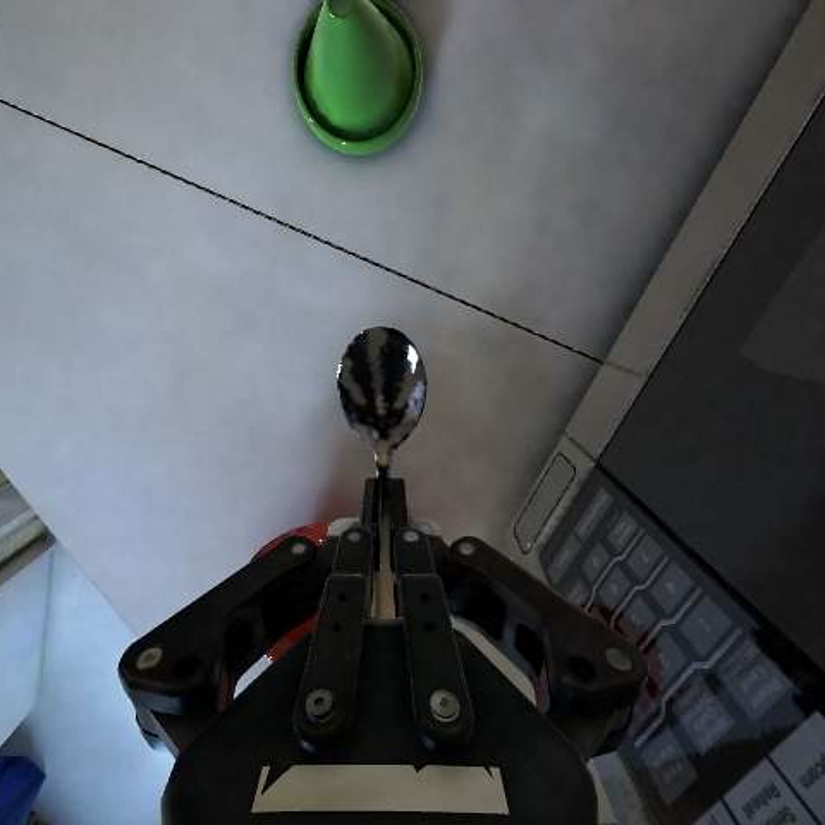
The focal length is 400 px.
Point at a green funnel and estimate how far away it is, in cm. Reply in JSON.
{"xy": [366, 48], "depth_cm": 17.2}
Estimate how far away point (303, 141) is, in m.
0.230
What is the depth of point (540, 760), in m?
0.078
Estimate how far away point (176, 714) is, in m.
0.090
